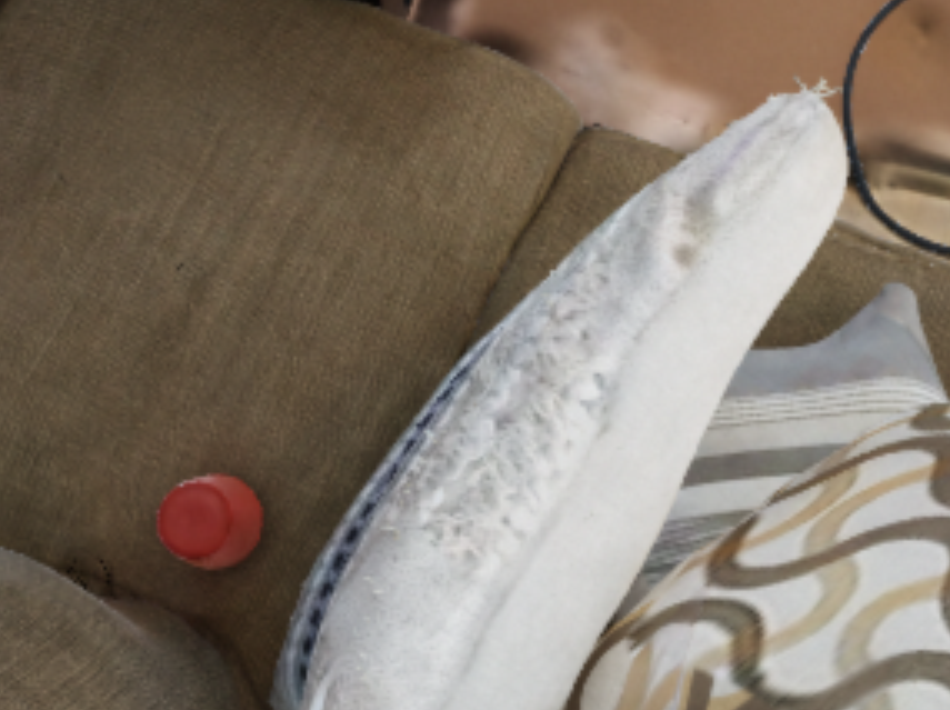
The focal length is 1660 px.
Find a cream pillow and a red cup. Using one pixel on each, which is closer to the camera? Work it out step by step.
Cream pillow: at (525, 585), depth ≈ 99.8 cm
Red cup: at (201, 538), depth ≈ 130.7 cm
Compare the depths: 99.8 < 130.7
Closer to the camera: cream pillow
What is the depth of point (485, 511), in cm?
100.7
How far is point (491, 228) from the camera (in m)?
1.479
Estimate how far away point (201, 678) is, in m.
1.273
